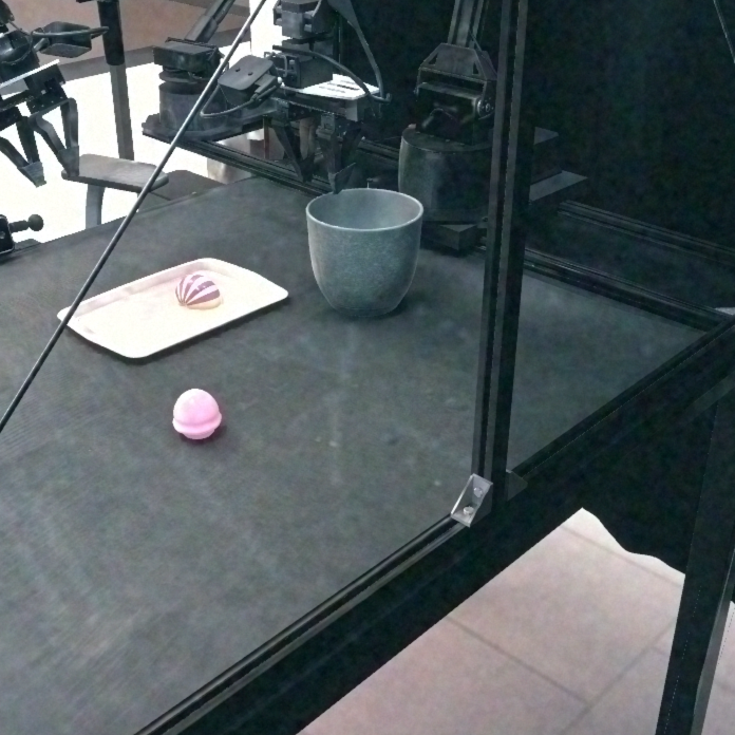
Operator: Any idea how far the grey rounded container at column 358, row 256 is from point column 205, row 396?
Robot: Close to 9.9 inches.
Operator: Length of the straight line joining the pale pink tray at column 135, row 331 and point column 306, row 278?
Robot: About 8.8 inches, straight-line.
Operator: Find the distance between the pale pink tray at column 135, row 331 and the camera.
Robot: It's about 44.9 inches away.
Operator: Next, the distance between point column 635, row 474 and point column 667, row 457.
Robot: Close to 2.5 inches.
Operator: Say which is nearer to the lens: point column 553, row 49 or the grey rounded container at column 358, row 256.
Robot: the grey rounded container at column 358, row 256
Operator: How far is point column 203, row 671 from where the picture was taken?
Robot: It's about 28.5 inches away.
